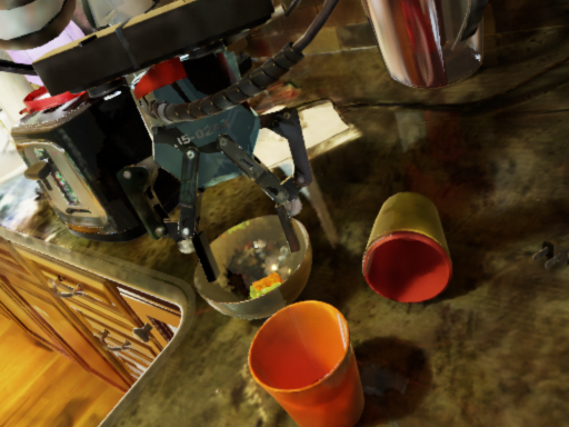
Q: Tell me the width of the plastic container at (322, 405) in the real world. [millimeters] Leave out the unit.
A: 69
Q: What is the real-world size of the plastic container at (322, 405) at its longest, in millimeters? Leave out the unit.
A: 99
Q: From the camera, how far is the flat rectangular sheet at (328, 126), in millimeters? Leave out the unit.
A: 760
